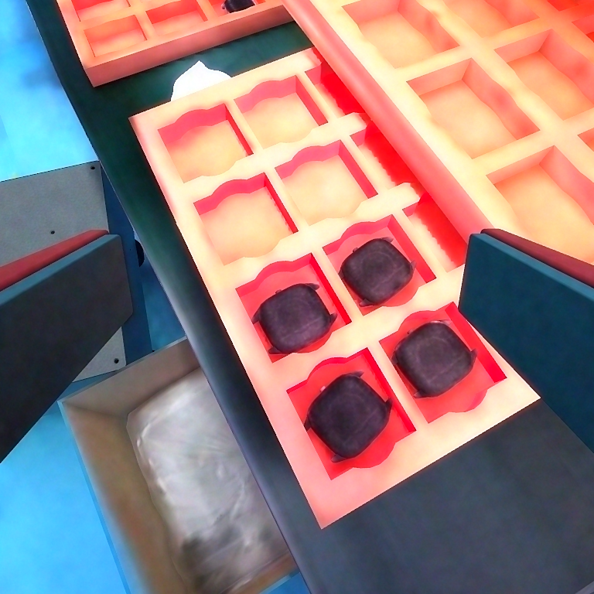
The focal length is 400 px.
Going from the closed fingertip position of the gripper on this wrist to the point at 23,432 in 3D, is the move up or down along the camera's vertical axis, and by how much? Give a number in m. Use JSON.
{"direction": "down", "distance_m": 0.030}

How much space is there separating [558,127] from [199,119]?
0.27m

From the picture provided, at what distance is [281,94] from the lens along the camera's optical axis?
0.36 meters

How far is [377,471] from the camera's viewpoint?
23.4 cm

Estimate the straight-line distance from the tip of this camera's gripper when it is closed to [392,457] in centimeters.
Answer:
17.7

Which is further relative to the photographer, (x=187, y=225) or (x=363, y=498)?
(x=187, y=225)

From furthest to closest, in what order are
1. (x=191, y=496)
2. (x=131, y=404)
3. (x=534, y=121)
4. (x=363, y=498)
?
(x=131, y=404), (x=191, y=496), (x=534, y=121), (x=363, y=498)

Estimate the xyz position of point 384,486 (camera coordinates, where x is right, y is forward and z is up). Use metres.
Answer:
(0.051, 0.232, -0.109)

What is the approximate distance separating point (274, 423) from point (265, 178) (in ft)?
0.60

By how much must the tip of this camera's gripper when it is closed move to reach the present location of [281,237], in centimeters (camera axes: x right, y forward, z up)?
(-1.2, 20.2, 3.5)

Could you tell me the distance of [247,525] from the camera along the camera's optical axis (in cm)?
64.3

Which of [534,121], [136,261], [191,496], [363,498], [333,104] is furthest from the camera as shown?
[136,261]

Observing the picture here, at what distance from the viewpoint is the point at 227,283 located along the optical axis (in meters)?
0.28

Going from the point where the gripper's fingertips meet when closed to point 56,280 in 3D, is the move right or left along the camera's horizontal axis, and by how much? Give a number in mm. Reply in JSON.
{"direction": "left", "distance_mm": 39}

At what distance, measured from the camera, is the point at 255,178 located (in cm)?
31.1

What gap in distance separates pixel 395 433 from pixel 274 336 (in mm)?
100

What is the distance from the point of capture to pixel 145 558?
58.9 centimetres

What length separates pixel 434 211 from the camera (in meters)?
0.32

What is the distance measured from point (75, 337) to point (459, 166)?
0.26 m

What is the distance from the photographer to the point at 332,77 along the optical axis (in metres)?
0.37

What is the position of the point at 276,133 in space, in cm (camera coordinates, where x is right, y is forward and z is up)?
(-1.8, 34.4, 14.0)

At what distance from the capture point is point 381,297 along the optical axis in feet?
0.91

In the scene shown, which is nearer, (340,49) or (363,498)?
(363,498)

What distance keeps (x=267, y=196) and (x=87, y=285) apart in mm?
260

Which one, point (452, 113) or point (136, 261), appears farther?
point (136, 261)

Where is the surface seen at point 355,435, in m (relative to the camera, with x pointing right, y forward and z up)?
(0.036, 0.246, -0.085)

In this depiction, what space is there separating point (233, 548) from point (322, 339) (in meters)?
0.52
